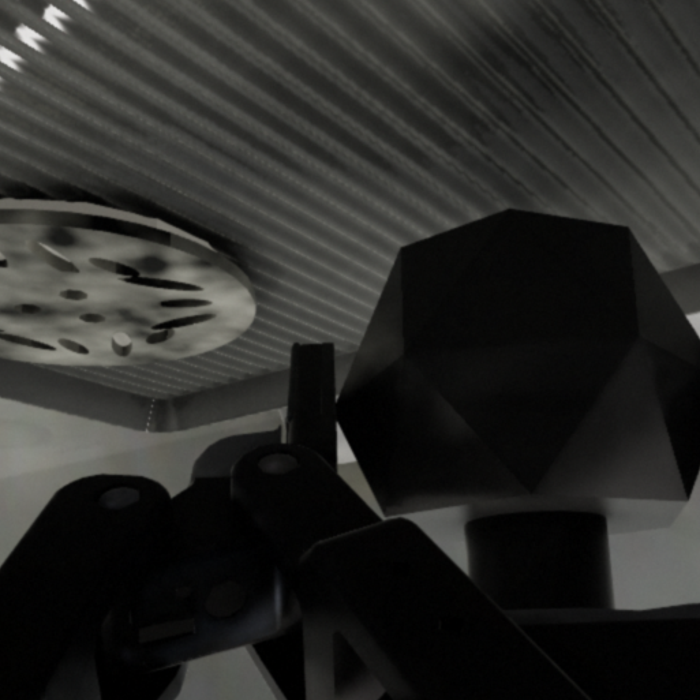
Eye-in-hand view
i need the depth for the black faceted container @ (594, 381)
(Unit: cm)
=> 13.4 cm
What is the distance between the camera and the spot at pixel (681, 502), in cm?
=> 14.1 cm
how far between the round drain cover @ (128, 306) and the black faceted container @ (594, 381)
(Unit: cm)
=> 11.8 cm
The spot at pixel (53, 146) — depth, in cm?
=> 17.0 cm
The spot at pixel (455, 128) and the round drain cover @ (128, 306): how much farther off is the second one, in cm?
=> 5.2 cm
